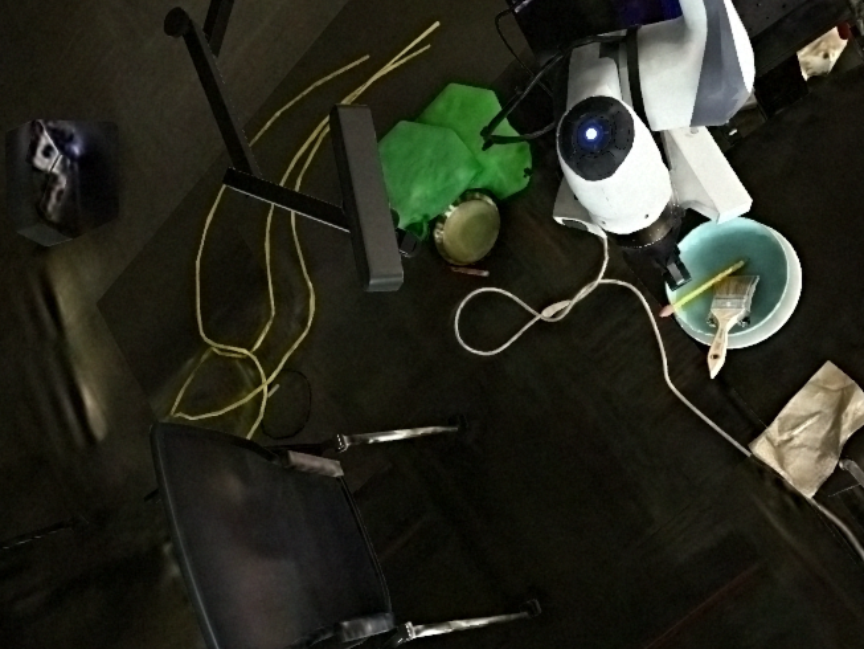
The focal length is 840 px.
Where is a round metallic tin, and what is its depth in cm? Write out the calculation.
Location: (458, 228)
Opposite edges: (440, 255), (497, 205)
Size in pixels = √((497 - 440)² + (255 - 205)²) = 76 px
Real size ≈ 20.3 cm
Depth = focal length · real size / size in pixels = 840 · 20.3 / 76 = 224.4 cm
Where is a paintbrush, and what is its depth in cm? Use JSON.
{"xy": [723, 307], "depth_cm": 117.7}
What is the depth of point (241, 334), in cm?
260.0
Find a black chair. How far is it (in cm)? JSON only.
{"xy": [277, 596], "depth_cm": 146.8}
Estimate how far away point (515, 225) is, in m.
2.209
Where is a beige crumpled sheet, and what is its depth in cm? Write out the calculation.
Location: (810, 423)
Opposite edges: (778, 472), (854, 381)
Size in pixels = √((854 - 778)² + (472 - 381)²) = 119 px
Real size ≈ 15.8 cm
Depth = focal length · real size / size in pixels = 840 · 15.8 / 119 = 111.5 cm
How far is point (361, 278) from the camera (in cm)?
72.4
